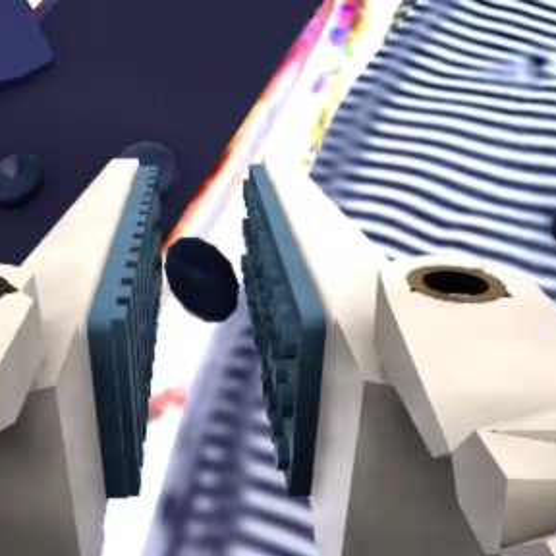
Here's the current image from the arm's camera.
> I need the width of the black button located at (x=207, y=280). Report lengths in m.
0.011 meters
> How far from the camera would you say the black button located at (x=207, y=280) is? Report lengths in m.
0.103 meters
